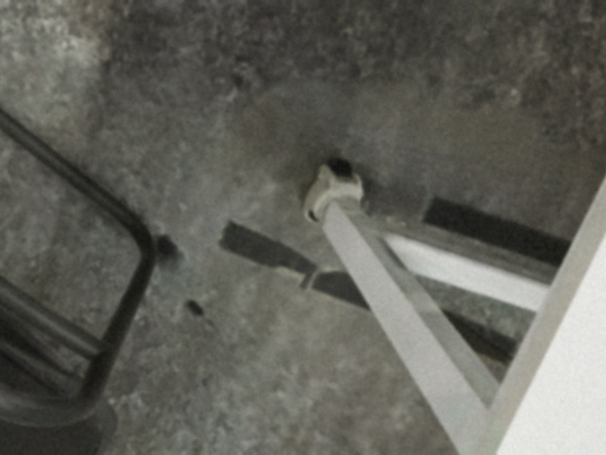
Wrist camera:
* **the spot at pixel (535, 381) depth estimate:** 0.6 m
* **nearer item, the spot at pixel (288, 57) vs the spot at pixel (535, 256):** the spot at pixel (288, 57)
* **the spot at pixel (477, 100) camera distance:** 1.4 m
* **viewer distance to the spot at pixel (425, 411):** 1.6 m
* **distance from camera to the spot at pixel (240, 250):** 1.4 m
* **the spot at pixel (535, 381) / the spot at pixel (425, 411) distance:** 1.0 m
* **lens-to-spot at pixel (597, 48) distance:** 1.4 m
